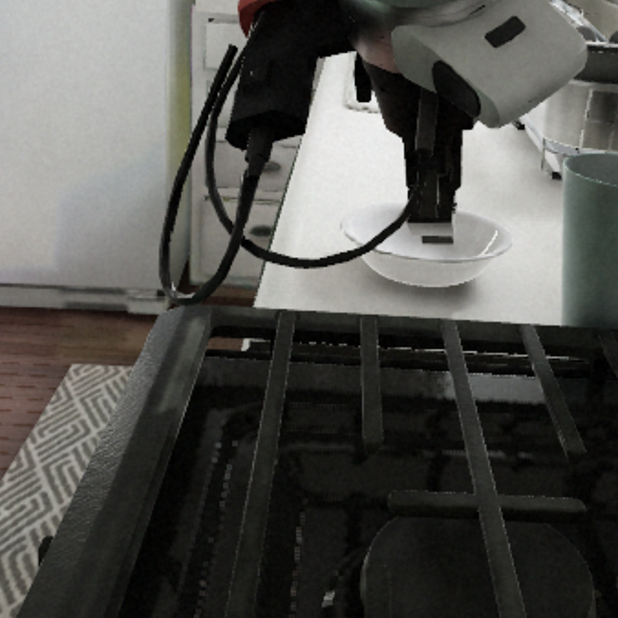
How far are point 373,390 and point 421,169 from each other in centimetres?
12.5

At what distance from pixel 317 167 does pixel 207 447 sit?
21.92 inches

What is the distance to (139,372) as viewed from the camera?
530mm

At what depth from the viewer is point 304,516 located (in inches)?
20.40

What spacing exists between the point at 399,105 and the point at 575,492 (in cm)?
23.9

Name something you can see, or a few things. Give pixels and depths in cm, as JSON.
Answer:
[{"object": "teal cup", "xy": [604, 262], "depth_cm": 58.5}]

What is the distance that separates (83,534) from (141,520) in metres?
0.024

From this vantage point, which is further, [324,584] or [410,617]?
[324,584]

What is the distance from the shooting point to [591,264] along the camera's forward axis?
0.591 meters

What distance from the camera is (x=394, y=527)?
18.16 inches

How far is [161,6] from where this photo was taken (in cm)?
237.0

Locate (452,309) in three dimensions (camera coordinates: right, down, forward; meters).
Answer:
(0.106, 0.001, 0.696)

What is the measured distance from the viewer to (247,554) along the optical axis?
15.20 inches

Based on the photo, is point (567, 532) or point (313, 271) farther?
point (313, 271)

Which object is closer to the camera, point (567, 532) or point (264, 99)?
point (264, 99)

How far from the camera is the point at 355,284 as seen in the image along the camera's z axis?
732mm

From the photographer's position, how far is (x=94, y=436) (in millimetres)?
2199

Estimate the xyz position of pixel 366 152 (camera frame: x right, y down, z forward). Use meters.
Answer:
(0.067, -0.182, 1.094)
